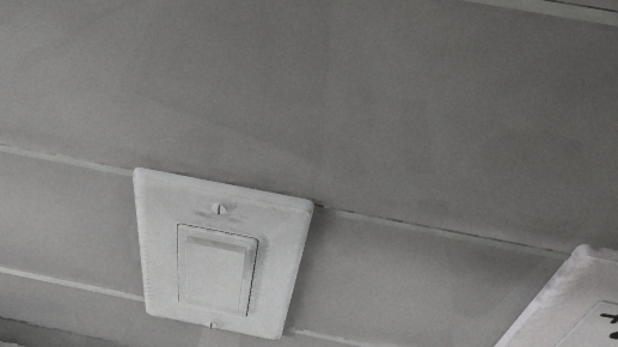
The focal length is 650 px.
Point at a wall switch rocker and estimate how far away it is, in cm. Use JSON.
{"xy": [216, 265], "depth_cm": 27.4}
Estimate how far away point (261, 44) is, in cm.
19.7
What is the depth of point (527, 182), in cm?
21.9
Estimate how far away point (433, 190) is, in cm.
23.2
